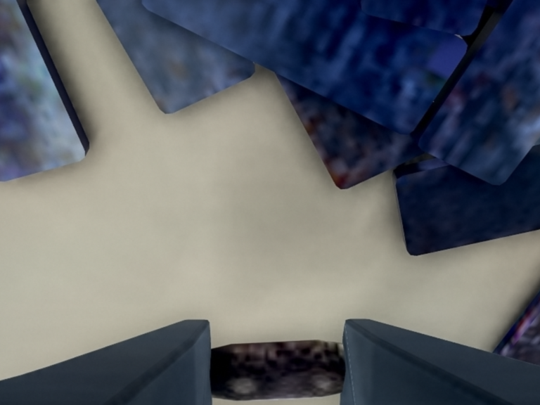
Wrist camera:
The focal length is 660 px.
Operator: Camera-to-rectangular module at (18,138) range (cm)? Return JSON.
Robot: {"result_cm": 6.5}
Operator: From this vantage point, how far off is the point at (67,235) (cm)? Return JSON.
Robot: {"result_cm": 7.4}
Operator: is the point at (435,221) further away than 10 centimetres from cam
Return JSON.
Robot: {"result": false}
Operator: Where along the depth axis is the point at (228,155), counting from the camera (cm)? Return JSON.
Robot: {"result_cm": 6.9}
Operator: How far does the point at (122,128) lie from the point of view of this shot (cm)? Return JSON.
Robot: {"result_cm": 6.8}
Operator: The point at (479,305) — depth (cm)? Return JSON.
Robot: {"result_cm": 8.0}
